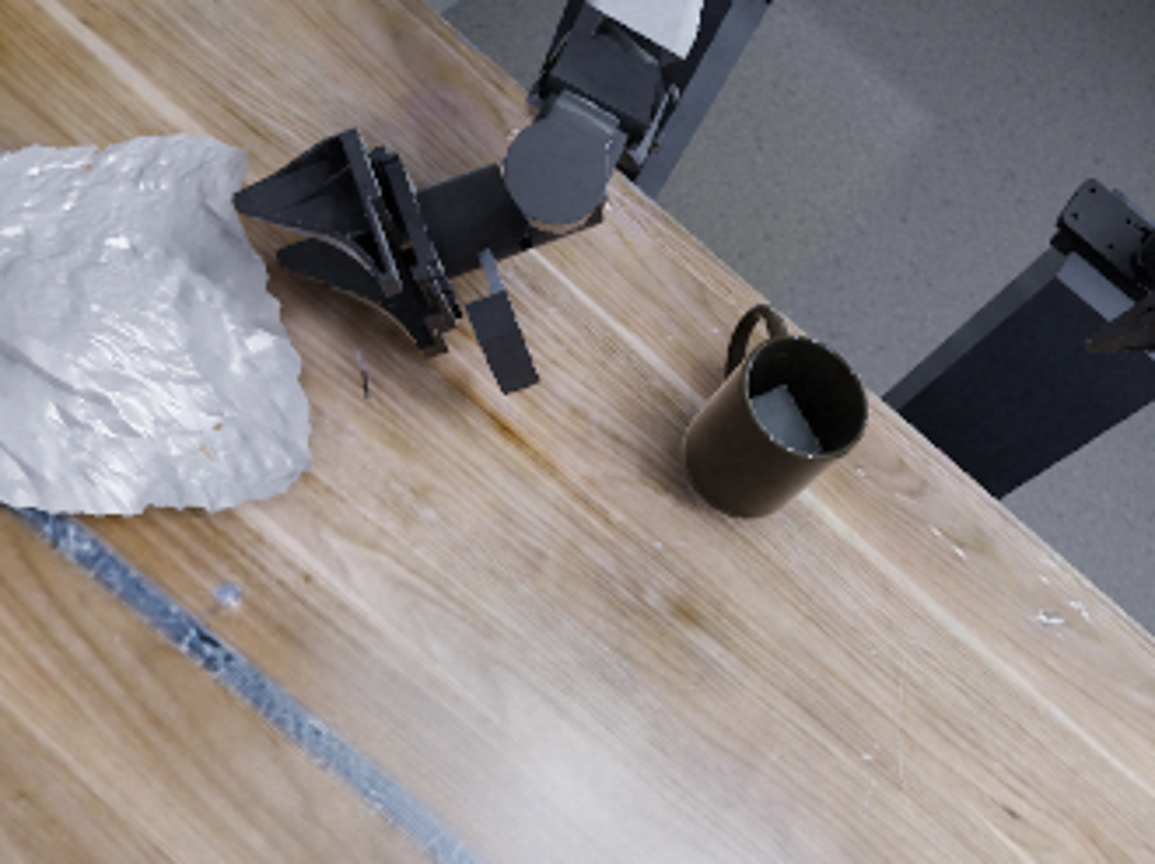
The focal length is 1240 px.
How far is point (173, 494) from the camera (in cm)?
73.6
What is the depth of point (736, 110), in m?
2.169
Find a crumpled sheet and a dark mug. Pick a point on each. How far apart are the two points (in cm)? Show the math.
Crumpled sheet: pixel (33, 330), depth: about 73.0 cm
Dark mug: pixel (729, 449), depth: about 79.3 cm
Offset across the image: about 42.2 cm
Depth offset = 79.3 - 73.0 = 6.3 cm
Straight-line distance = sqrt(offset across the image^2 + depth offset^2) = sqrt(42.2^2 + 6.3^2) = 42.7 cm
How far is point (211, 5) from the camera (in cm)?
88.4
